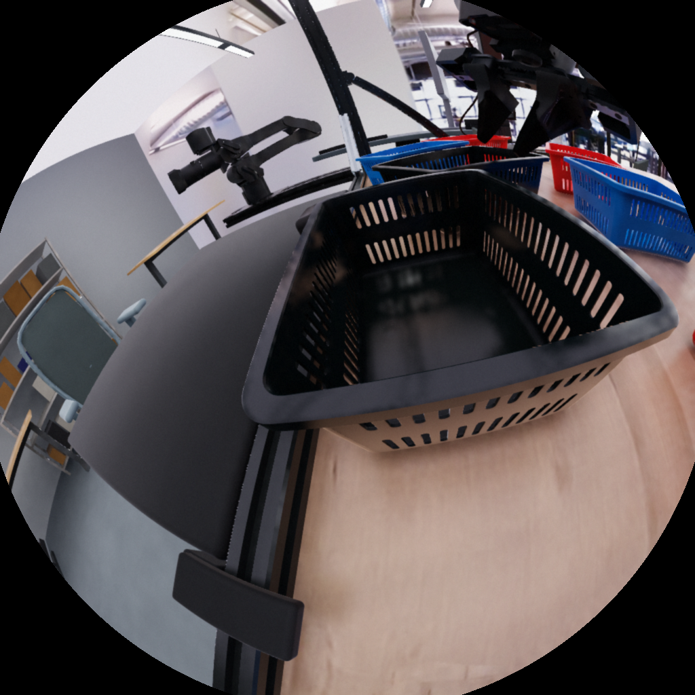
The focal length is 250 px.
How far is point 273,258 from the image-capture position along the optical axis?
0.239 m

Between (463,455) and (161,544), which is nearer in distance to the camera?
(463,455)

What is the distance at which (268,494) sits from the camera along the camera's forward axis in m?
0.075

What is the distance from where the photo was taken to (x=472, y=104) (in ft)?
1.029

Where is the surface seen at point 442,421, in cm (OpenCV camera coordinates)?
(2.5, 2.0, 6.2)

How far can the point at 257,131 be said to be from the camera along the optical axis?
46.9 cm

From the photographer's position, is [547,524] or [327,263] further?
[327,263]

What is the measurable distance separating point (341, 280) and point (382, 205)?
22.4 centimetres

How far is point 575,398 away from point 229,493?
0.140 metres

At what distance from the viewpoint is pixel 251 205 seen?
574 mm

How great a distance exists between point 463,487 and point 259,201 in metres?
0.723

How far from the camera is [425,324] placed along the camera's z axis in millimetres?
128

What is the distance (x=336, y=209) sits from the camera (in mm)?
150

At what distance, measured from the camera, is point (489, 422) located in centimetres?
6.8

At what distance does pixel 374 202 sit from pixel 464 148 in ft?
0.669

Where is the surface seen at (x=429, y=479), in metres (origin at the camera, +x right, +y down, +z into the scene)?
(0.030, 0.049, 0.081)

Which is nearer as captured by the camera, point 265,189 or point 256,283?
point 256,283
